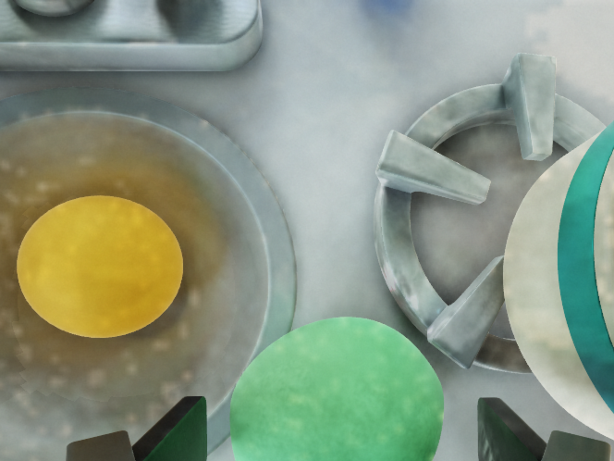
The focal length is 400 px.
how far r the fingers from pixel (6, 151)
Report lengths in millimetres. Digits only.
Answer:
178
In this image, is pixel (116, 340) less than 320 mm from the tips of the fingers?
Answer:
yes
Do you need to move left to be aligned with pixel (249, 15)?
Answer:
yes
What's the depth of pixel (249, 15) in this frame (millimetres)? Digits only.
Answer:
166
